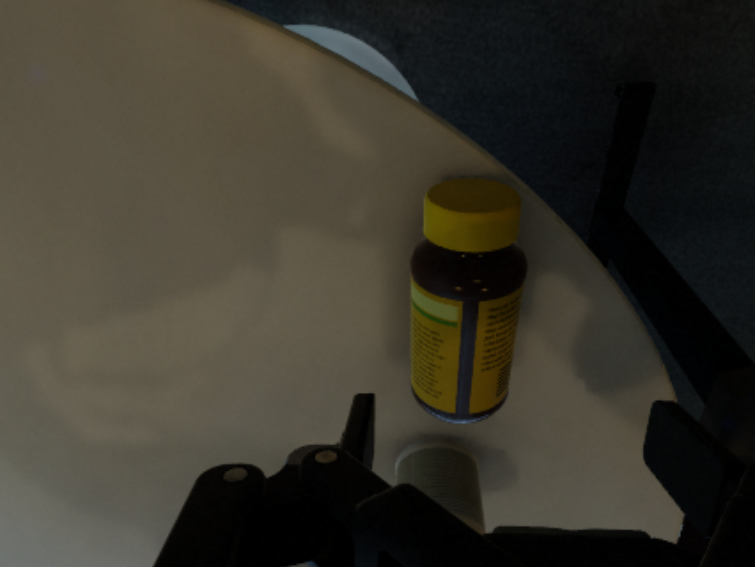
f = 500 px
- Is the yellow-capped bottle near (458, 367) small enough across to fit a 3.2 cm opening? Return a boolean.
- False
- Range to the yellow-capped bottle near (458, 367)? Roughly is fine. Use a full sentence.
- Relative to the camera, the yellow-capped bottle near (458, 367) sits at a depth of 22 cm.
